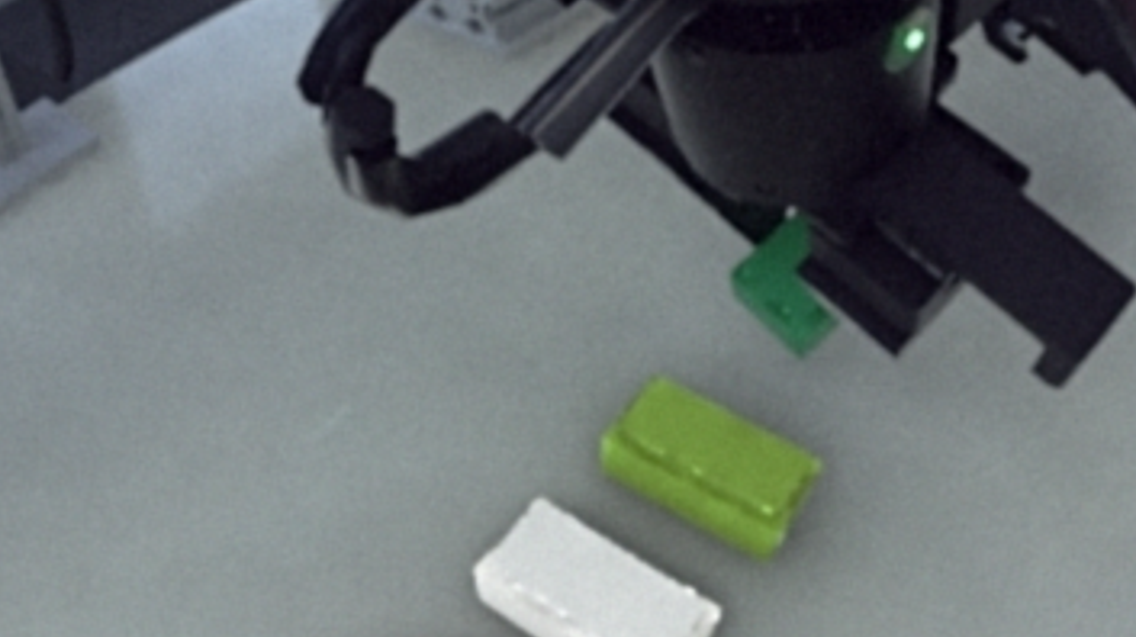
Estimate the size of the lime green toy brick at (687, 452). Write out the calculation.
Real size ≈ 6.3 cm
Edge pixels: (621, 416), (797, 513)
Size in the image = √((797 − 621)² + (513 − 416)²) = 201 px
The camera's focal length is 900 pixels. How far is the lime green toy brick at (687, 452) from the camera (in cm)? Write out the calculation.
Distance from the camera = focal length × real size / size in the image = 900 × 6.3 / 201 = 28.2 cm
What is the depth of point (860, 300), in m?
0.19
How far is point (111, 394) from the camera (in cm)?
30.2
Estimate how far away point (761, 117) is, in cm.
15.2
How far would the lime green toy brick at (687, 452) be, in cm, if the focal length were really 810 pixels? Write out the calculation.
Distance from the camera = focal length × real size / size in the image = 810 × 6.3 / 201 = 25.4 cm
